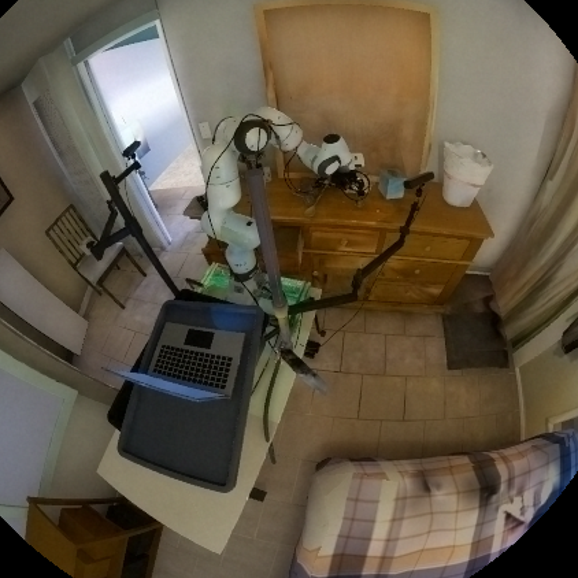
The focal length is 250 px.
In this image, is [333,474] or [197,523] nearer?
[197,523]

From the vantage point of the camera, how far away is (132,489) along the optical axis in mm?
639

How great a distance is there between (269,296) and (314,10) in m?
1.40

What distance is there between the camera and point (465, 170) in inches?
38.97

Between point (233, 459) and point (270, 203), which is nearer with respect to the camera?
point (233, 459)

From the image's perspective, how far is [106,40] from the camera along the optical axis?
2.287 feet

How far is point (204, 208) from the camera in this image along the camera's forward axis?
51.69 inches

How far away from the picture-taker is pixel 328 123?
1.16 meters

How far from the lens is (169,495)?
0.65 metres

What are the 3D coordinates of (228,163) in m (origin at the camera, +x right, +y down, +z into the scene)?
(-0.172, -0.357, 0.647)

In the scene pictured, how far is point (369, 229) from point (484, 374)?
1441 mm

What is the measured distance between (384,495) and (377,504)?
0.04 meters

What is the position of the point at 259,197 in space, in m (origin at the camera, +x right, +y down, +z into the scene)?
(-0.049, -0.155, 0.410)

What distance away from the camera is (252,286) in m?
1.02

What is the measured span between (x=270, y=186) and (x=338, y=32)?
98.7 cm

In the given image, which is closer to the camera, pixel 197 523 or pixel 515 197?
pixel 197 523

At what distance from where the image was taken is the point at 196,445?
1.978 ft
